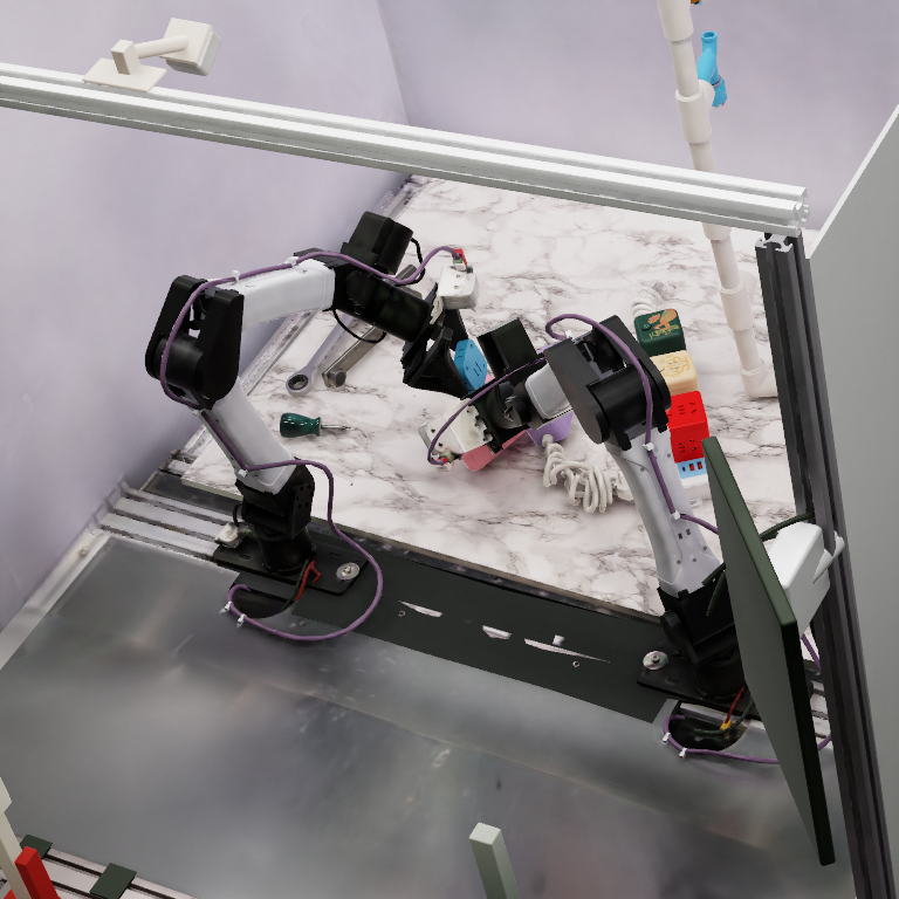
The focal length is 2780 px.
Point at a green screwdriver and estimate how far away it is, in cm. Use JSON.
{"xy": [315, 426], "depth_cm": 363.0}
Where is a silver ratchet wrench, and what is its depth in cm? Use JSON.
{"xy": [330, 341], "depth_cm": 375.0}
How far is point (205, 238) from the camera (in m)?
3.694
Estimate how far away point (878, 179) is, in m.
2.380
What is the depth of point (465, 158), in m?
2.351
